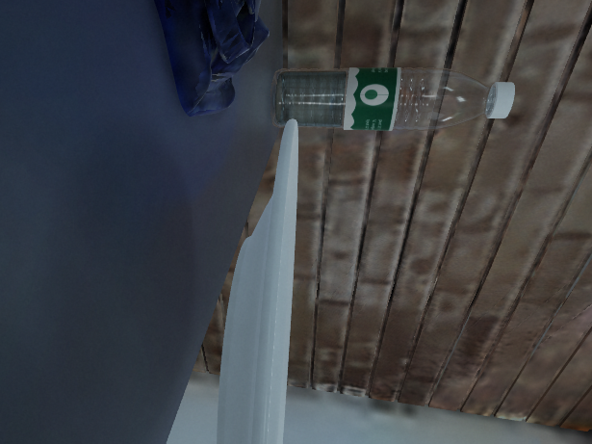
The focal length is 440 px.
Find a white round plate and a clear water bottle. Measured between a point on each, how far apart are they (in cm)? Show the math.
White round plate: pixel (264, 392), depth ~ 7.1 cm
Clear water bottle: pixel (376, 98), depth ~ 44.6 cm
Offset across the image ~ 24.8 cm
Depth offset = 44.6 - 7.1 = 37.5 cm
Distance = sqrt(offset across the image**2 + depth offset**2) = sqrt(24.8**2 + 37.5**2) = 45.0 cm
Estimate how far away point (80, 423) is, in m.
0.172
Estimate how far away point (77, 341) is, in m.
0.164
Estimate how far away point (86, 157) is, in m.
0.158
